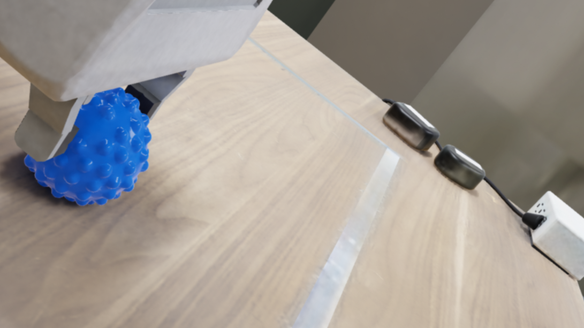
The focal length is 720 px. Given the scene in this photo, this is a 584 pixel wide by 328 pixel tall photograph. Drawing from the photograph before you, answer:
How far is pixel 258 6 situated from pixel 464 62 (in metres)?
1.77

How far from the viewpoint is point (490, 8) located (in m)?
2.02

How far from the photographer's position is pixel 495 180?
2.12 meters

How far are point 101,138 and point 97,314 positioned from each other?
3.19 inches

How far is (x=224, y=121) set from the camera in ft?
1.89

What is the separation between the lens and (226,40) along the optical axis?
1.256ft

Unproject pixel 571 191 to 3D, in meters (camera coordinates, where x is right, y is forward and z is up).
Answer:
(0.800, 2.080, -0.078)

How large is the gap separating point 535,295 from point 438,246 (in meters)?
0.14

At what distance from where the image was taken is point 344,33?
6.996 feet

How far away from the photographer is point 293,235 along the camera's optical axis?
0.48 m

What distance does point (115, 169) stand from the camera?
1.105 ft

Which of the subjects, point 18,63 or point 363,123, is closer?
point 18,63

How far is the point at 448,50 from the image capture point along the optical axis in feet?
6.80

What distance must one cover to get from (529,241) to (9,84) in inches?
26.88

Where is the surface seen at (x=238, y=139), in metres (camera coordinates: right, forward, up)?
(-0.042, 0.563, 0.019)

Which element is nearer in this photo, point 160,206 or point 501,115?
point 160,206

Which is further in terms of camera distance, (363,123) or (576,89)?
(576,89)
